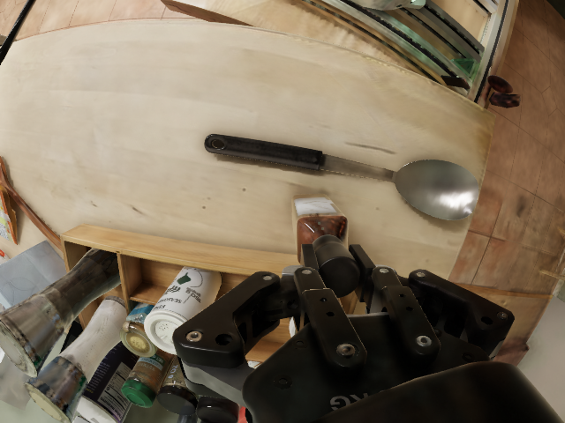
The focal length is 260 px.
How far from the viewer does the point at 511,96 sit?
0.25m

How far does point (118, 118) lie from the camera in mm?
256

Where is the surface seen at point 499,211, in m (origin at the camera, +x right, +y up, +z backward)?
(1.364, -0.003, -1.242)

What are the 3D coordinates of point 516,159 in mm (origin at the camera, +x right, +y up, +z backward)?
(1491, 329, -1160)

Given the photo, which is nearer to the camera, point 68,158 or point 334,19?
point 68,158

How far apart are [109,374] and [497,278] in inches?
82.40

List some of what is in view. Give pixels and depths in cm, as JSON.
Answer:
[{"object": "dark pepper grinder", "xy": [94, 275], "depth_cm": 23.4}, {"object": "brown bottle", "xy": [317, 231], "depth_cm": 17.8}, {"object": "wooden spoon", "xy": [24, 205], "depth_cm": 26.9}, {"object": "black handled spoon", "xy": [440, 184], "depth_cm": 26.3}, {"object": "salt grinder", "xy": [54, 389], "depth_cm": 13.8}]

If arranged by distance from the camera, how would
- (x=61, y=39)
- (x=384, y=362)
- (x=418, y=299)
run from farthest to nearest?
(x=61, y=39), (x=418, y=299), (x=384, y=362)

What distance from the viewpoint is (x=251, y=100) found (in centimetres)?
25.6

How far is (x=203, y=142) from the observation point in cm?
26.6

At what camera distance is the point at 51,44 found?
0.22m

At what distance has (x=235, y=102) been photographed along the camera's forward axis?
0.840ft

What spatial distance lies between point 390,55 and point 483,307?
0.38 m

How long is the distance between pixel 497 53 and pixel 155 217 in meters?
0.59

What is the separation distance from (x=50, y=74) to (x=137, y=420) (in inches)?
20.92

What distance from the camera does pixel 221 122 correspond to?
261 millimetres

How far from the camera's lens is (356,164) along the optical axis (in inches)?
10.57

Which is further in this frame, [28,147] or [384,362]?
[28,147]
